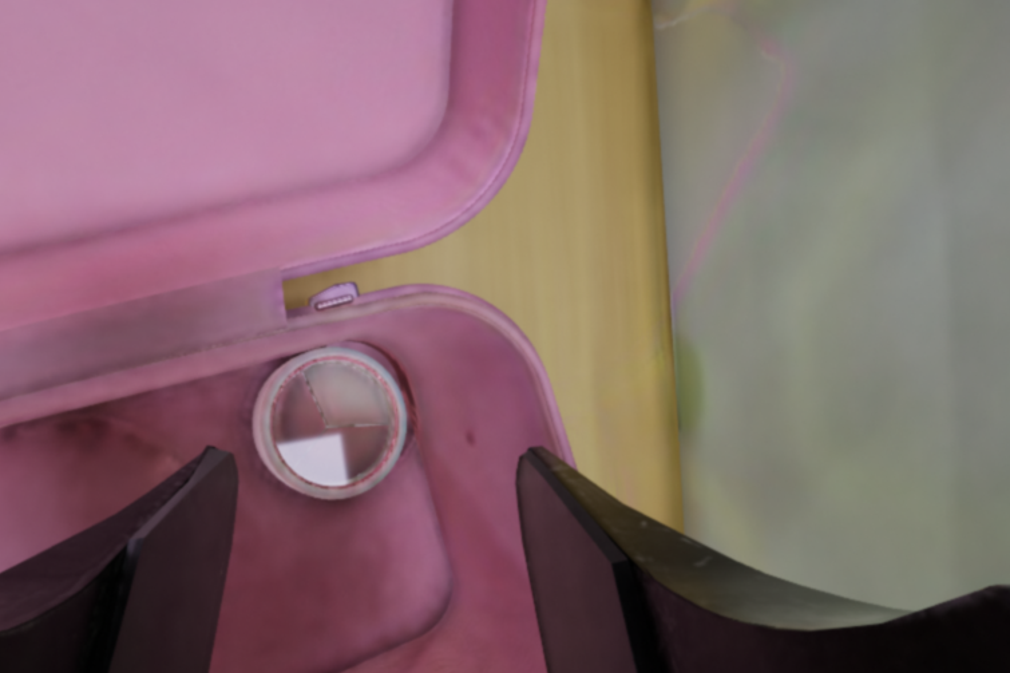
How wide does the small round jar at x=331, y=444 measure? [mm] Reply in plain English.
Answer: Width-wise, the small round jar at x=331, y=444 comes in at 49 mm.
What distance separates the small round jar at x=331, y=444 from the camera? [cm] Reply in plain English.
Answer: The small round jar at x=331, y=444 sits 23 cm from the camera.
